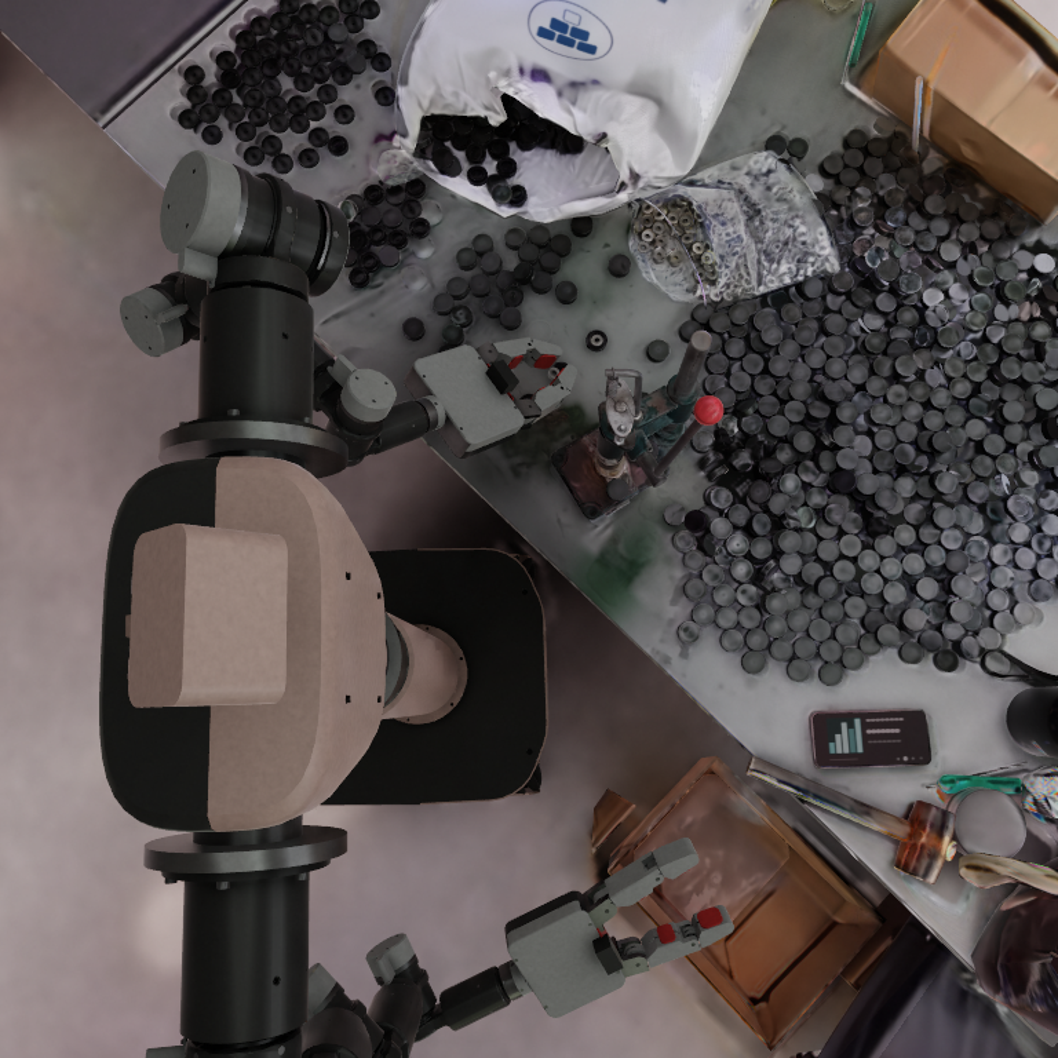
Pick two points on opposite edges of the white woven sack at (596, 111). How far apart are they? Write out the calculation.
Physical span ≈ 52.4 cm
Edge pixels: (393, 111), (721, 111)
Apparent span = 721 - 393 = 328 px
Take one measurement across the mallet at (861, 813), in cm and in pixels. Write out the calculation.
Physical span ≈ 29.7 cm
Edge pixels: (748, 765), (954, 854)
Apparent span = sqrt((954 - 748)^2 + (854 - 765)^2) = 224 px
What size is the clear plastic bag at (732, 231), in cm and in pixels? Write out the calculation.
Physical span ≈ 28.6 cm
Edge pixels: (638, 259), (815, 208)
Apparent span = sqrt((815 - 638)^2 + (259 - 208)^2) = 184 px
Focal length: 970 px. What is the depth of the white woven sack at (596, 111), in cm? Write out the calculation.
Depth = focal length * physical span / apparent span = 970 * 52.4 / 328 = 155.0 cm
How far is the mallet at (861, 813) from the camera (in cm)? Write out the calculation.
Depth = focal length * physical span / apparent span = 970 * 29.7 / 224 = 128.6 cm
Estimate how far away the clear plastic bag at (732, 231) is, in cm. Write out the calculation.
Depth = focal length * physical span / apparent span = 970 * 28.6 / 184 = 150.8 cm
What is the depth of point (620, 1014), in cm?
200.3
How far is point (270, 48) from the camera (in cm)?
163.0
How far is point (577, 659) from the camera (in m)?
2.130
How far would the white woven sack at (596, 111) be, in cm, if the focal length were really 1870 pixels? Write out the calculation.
Depth = focal length * physical span / apparent span = 1870 * 52.4 / 328 = 298.7 cm
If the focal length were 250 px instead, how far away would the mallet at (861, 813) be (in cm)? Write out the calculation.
Depth = focal length * physical span / apparent span = 250 * 29.7 / 224 = 33.1 cm
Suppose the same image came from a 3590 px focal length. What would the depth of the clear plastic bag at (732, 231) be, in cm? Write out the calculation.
Depth = focal length * physical span / apparent span = 3590 * 28.6 / 184 = 558.0 cm
